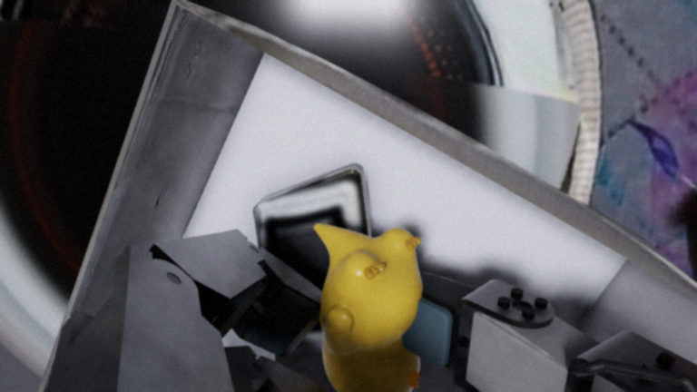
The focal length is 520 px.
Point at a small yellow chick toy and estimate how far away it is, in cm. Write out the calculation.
Pixel: (359, 303)
Edge pixels: (320, 309), (417, 305)
Size in pixels = √((417 − 320)² + (309 − 305)²) = 97 px
True size ≈ 3.3 cm
Distance from the camera = focal length × true size / size in pixels = 520 × 3.3 / 97 = 17.7 cm
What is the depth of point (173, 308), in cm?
10.7
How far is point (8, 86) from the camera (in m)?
0.236
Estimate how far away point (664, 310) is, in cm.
18.8
